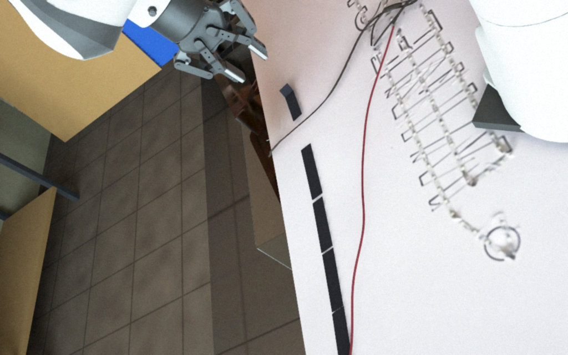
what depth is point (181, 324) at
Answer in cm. 206.8
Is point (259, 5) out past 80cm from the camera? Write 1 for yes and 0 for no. 1
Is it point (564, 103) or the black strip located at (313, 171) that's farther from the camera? black strip located at (313, 171)
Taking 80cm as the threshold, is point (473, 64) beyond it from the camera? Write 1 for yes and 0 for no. 0
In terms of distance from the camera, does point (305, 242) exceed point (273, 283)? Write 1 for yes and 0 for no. 0
